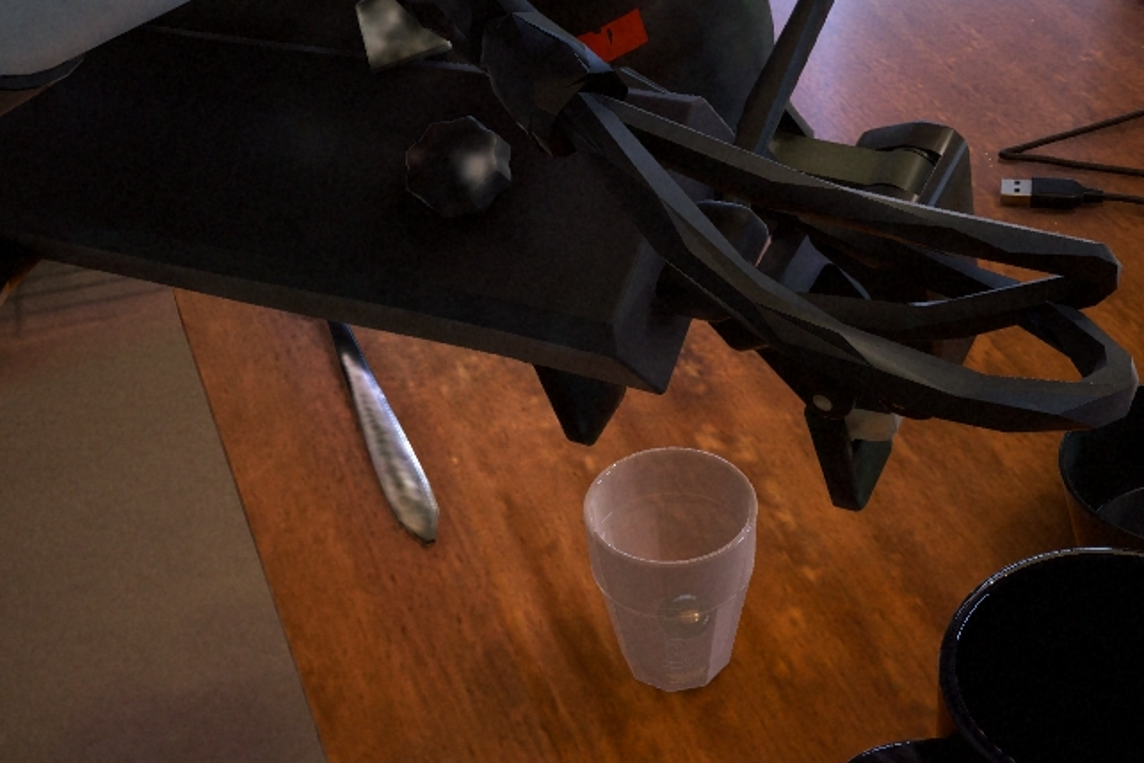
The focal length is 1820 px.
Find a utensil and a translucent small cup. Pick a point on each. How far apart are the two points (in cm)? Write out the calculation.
Utensil: pixel (417, 493), depth ≈ 62.9 cm
Translucent small cup: pixel (653, 505), depth ≈ 55.8 cm
Offset in the image plane ≈ 8.0 cm
Depth offset = 62.9 - 55.8 = 7.1 cm
Distance = √(offset in the image plane² + depth offset²) = √(8.0² + 7.1²) = 10.7 cm
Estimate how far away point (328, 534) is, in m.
0.62
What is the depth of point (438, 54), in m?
0.27
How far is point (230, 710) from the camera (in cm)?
163.1
